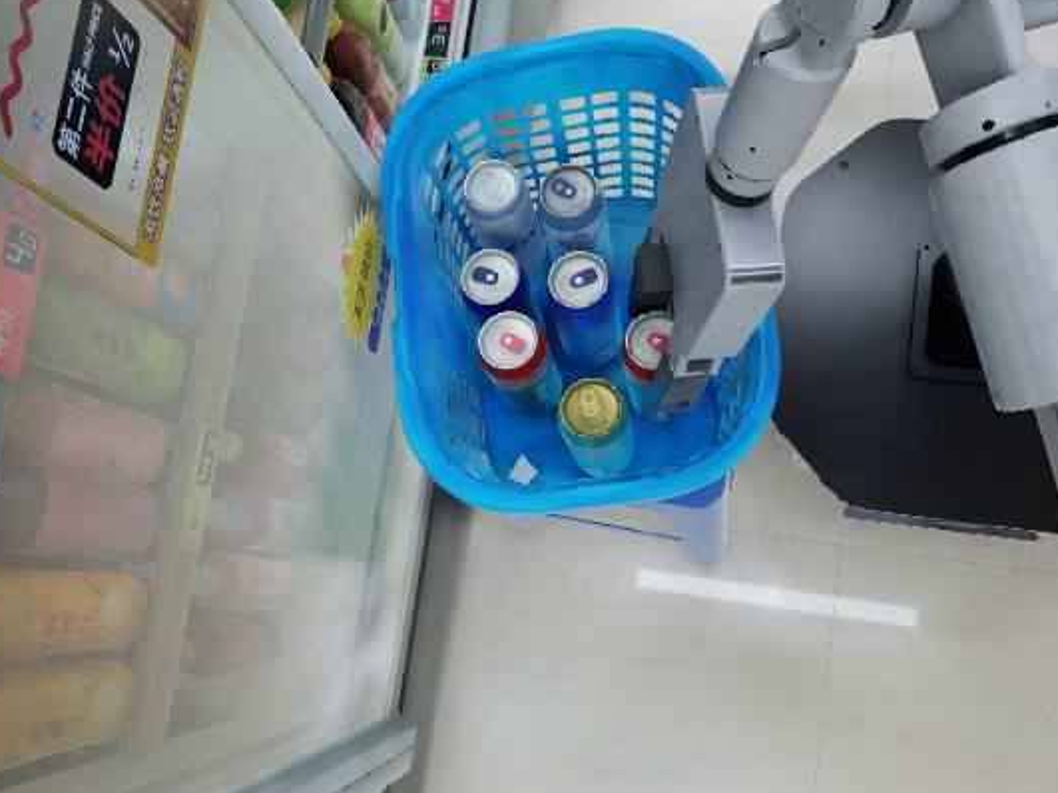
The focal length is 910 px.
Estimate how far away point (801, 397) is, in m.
1.160
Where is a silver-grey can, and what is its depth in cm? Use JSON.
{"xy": [580, 216], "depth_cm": 85.3}
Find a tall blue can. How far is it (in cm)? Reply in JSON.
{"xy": [596, 305], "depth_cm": 83.6}
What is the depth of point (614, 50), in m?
0.800
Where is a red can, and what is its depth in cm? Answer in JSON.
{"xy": [527, 393], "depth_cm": 89.2}
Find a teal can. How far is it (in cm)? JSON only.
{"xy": [606, 411], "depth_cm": 80.9}
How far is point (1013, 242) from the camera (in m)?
0.411
